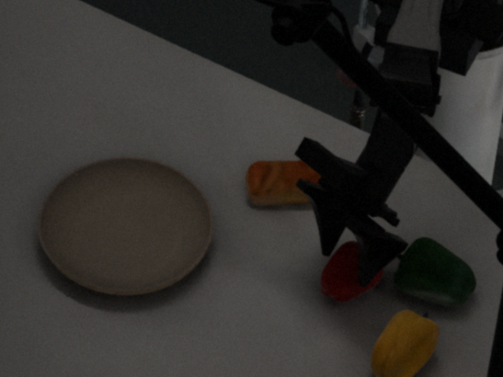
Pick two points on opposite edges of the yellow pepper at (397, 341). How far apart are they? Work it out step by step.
Actual size ≈ 6.7 cm
Edges: (382, 331), (426, 361)
Apparent size = sqrt((426 - 382)^2 + (361 - 331)^2) = 53 px
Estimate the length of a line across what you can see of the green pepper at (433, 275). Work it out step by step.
Actual size ≈ 6.9 cm
Edges: (422, 298), (447, 249)
Apparent size = sqrt((447 - 422)^2 + (298 - 249)^2) = 55 px
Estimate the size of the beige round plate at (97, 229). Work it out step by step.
Actual size ≈ 22.1 cm
Edges: (37, 226), (213, 226)
Apparent size = 213 - 37 = 176 px
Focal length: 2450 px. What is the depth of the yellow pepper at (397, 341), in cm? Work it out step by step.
Distance = focal length * actual size / apparent size = 2450 * 6.7 / 53 = 309.7 cm
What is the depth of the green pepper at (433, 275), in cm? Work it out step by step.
Distance = focal length * actual size / apparent size = 2450 * 6.9 / 55 = 307.4 cm
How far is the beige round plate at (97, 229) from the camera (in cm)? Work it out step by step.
Distance = focal length * actual size / apparent size = 2450 * 22.1 / 176 = 307.6 cm
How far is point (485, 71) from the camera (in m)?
3.558
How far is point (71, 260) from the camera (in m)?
3.087
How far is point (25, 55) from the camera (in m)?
3.326
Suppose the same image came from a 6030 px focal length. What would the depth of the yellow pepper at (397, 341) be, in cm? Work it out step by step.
Distance = focal length * actual size / apparent size = 6030 * 6.7 / 53 = 762.3 cm
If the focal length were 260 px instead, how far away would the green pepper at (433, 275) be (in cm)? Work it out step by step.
Distance = focal length * actual size / apparent size = 260 * 6.9 / 55 = 32.6 cm
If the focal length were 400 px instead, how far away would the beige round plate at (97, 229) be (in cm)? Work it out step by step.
Distance = focal length * actual size / apparent size = 400 * 22.1 / 176 = 50.2 cm
